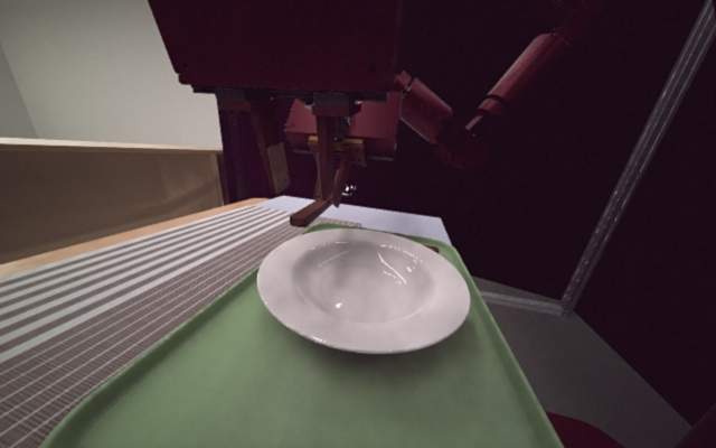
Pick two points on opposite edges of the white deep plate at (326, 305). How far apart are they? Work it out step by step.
True span ≈ 19.2 cm
Edges: (257, 279), (469, 303)
Apparent span = √((469 − 257)² + (303 − 279)²) = 213 px
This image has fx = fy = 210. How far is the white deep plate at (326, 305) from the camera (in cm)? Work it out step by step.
Depth = focal length × true span / apparent span = 210 × 19.2 / 213 = 18.9 cm
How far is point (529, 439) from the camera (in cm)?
12.6
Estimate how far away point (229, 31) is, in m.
0.118
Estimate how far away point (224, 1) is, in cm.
11.1
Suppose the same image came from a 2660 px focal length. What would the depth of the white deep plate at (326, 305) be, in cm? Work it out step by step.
Depth = focal length × true span / apparent span = 2660 × 19.2 / 213 = 239.8 cm
